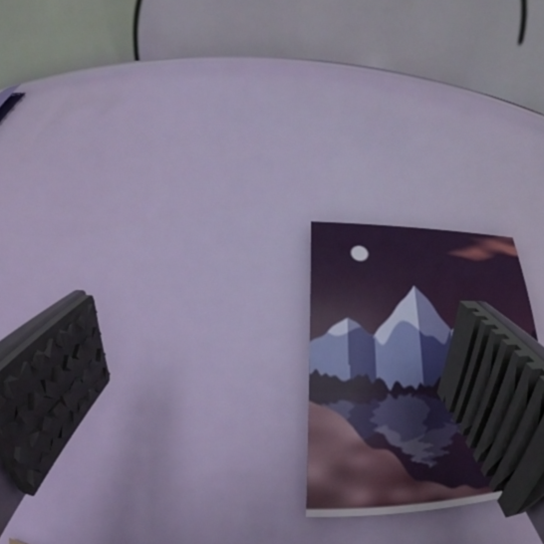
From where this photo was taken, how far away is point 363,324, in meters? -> Around 0.115 m.
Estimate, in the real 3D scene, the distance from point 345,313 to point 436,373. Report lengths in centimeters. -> Around 3.7 cm.
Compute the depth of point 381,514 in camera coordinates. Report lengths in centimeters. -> Around 8.5 cm.
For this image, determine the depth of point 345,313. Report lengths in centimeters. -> Around 11.7 cm.
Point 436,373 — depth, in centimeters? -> Around 10.5 cm.
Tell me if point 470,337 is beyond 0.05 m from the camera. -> Yes.
